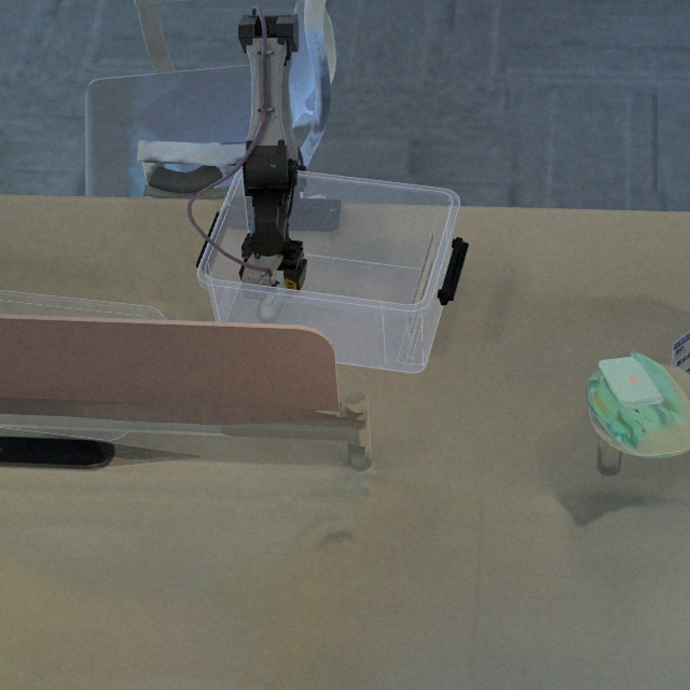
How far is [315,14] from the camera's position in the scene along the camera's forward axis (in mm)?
4064

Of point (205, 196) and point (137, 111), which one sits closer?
point (205, 196)

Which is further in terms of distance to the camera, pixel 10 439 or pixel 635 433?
pixel 10 439

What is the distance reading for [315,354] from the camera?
3321mm

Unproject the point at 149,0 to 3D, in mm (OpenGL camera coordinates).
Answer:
(-404, 711, -4548)

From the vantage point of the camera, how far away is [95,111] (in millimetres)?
4593

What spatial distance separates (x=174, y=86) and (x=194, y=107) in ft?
0.273

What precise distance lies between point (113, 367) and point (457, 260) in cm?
61.1

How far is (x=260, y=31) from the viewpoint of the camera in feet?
11.957

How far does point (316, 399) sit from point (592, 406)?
1.392 ft

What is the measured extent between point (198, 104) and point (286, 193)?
41.64 inches

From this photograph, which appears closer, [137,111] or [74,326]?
[74,326]

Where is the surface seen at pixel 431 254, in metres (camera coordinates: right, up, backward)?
(0.146, 0.152, -3.719)

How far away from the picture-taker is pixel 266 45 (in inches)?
140.79

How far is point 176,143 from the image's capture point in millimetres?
4229

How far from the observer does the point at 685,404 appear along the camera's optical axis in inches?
129.52

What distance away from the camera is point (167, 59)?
468.0 cm
